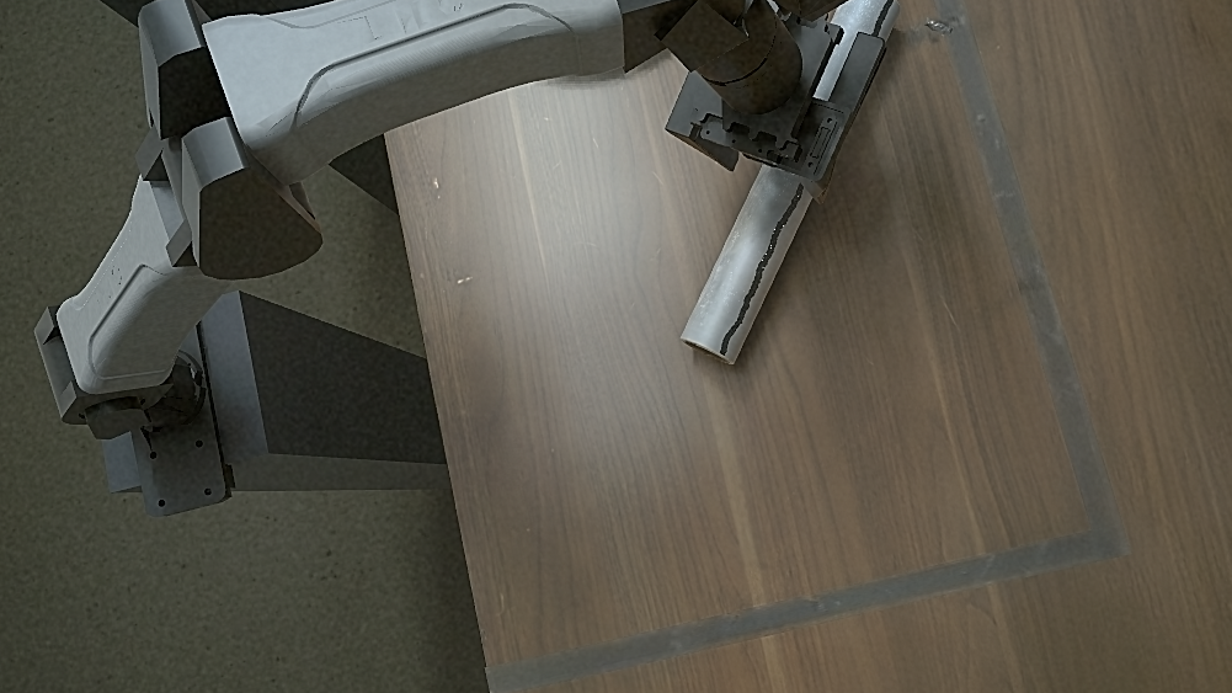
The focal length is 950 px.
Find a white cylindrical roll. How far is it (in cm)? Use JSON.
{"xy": [776, 223], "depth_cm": 70.9}
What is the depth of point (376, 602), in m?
1.639
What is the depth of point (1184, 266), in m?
0.721
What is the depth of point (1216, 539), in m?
0.700
